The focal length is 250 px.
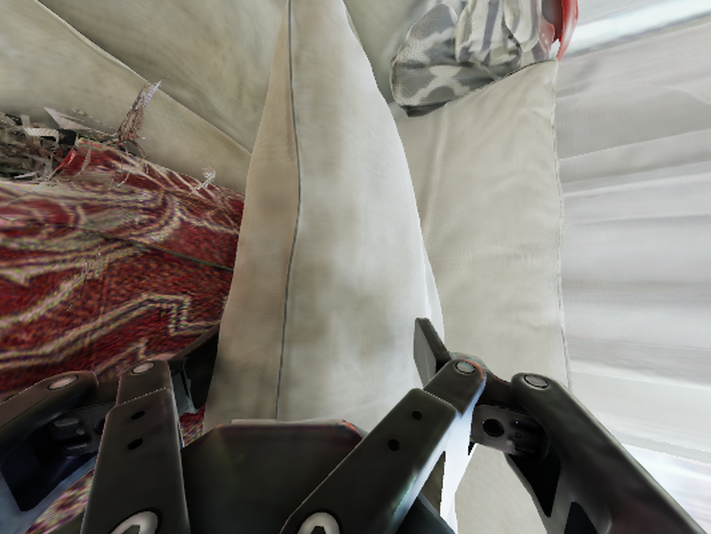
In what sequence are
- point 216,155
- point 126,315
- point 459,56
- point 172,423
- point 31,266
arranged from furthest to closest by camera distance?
point 459,56, point 216,155, point 126,315, point 31,266, point 172,423

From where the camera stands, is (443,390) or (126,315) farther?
(126,315)

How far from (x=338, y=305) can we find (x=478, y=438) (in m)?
0.062

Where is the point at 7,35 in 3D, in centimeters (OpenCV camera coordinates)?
(-13.6, -9.1, 10.2)

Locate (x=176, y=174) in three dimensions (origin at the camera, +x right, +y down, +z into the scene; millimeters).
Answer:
(-90, -47, 127)

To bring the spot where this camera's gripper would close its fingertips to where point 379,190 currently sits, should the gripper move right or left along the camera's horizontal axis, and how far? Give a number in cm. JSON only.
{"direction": "right", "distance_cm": 2.6}

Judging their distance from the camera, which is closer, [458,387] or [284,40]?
[458,387]

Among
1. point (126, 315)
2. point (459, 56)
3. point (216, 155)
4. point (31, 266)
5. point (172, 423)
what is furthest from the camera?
point (459, 56)

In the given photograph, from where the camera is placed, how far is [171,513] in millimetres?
37

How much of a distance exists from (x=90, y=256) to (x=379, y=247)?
0.113 metres

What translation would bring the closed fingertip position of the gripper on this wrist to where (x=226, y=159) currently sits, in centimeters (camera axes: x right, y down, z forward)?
(-7.6, -10.5, 3.8)

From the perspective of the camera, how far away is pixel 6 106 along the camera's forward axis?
0.102m

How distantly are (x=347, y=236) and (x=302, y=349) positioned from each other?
0.161 ft

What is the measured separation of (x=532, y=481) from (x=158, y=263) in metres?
0.158

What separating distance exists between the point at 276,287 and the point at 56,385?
0.064 metres

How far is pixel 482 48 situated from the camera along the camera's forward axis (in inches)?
18.97

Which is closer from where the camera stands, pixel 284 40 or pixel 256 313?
pixel 256 313

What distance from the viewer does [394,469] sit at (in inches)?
1.67

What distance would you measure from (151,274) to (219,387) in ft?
0.202

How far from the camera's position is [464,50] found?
19.06 inches

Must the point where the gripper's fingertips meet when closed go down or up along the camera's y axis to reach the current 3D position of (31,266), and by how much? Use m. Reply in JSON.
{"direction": "up", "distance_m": 0.031}

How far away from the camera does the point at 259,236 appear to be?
0.106 meters

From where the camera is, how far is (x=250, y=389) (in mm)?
87

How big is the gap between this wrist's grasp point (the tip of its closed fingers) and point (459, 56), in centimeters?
62.4

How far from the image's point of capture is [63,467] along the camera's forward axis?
0.073m

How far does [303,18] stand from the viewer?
11.8cm

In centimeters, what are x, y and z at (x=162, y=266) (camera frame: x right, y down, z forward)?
(-8.9, 0.0, 11.7)
